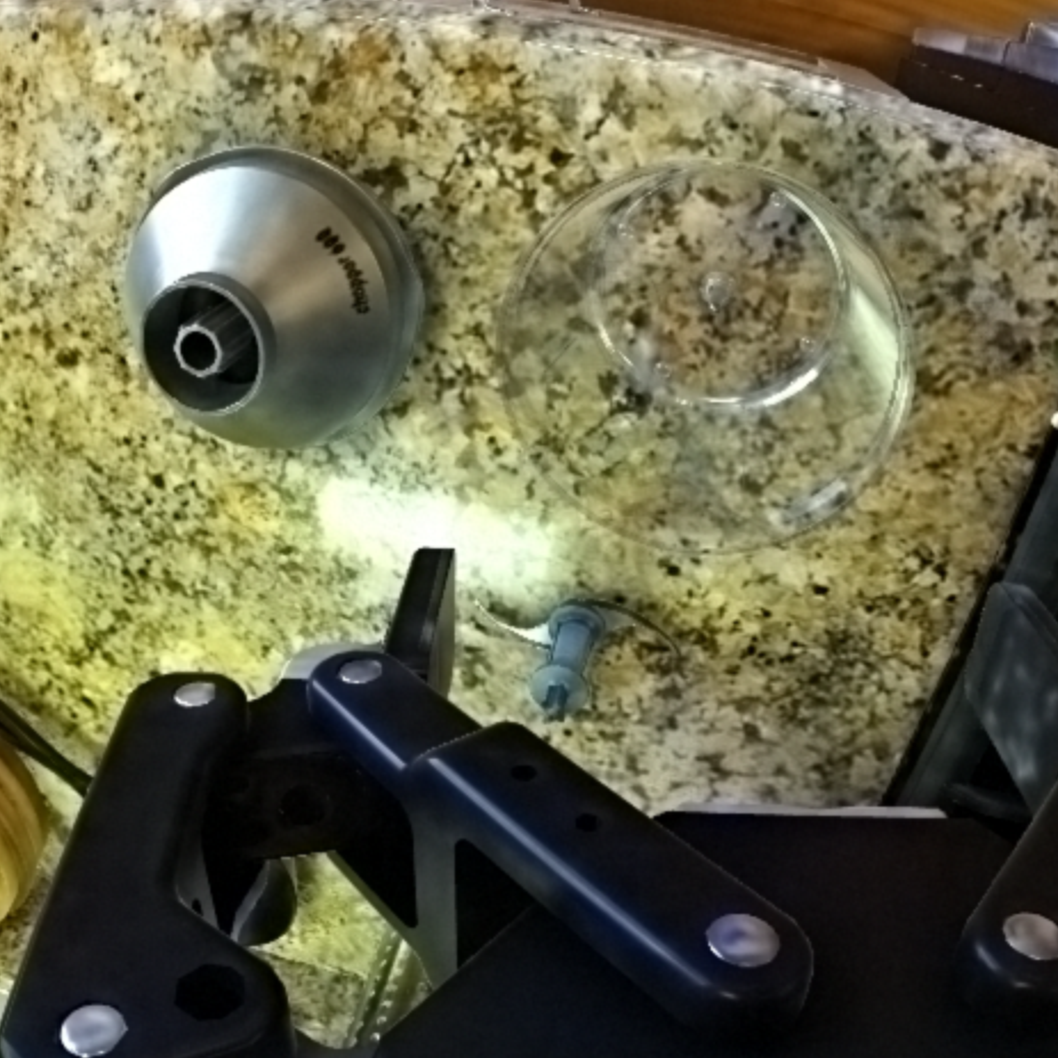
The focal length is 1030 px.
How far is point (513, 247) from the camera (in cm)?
40.3
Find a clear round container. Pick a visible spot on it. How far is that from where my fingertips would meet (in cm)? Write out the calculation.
Where the fingertips would meet: at (718, 580), depth: about 17.4 cm
Clear round container: at (691, 325), depth: about 40.7 cm
Ahead = object depth - fingertip depth = 40.7 - 17.4 = 23.3 cm
Right of the fingertips: about 1.8 cm
Down from the fingertips: about -12.1 cm
Total distance = sqrt(ahead^2 + right^2 + down^2) = sqrt(23.3^2 + 1.8^2 + (-12.1)^2) = 26.3 cm
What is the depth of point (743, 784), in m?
0.55
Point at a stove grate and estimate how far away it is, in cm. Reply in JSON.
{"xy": [1036, 563], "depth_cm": 42.9}
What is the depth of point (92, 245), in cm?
42.4
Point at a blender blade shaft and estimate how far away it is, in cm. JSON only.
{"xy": [563, 677], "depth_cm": 45.6}
